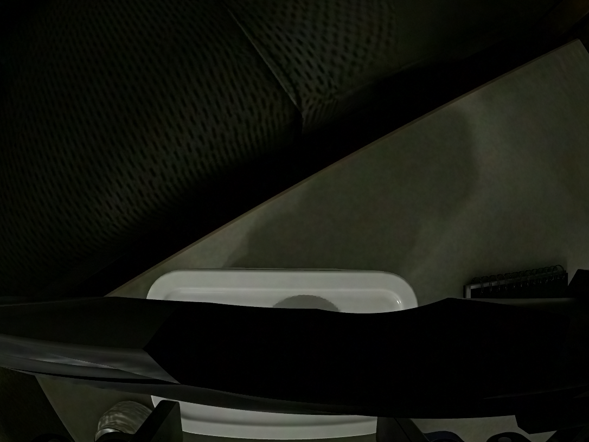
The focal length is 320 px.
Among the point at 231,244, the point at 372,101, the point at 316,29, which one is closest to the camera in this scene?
the point at 231,244

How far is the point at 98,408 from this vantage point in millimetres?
307

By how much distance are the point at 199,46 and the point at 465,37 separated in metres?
0.449

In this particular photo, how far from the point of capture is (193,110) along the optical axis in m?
0.400

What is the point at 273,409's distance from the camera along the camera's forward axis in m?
0.020

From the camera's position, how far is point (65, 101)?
0.365m

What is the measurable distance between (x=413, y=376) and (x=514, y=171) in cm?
45.7

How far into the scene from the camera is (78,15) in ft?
1.278

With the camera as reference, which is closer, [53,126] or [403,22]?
[53,126]

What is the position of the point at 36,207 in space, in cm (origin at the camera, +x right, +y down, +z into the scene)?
(-34.9, -2.0, 34.2)

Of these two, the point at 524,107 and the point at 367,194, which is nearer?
the point at 367,194

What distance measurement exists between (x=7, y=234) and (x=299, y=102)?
46.3cm

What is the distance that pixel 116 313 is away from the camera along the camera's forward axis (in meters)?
0.017

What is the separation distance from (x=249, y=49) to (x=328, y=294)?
15.89 inches

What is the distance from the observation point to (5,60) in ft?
1.161

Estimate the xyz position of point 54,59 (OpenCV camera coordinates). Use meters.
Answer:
(-0.378, -0.261, 0.370)

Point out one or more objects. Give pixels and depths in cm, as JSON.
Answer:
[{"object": "black book", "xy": [538, 285], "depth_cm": 32.8}]

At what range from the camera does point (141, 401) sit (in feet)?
1.026
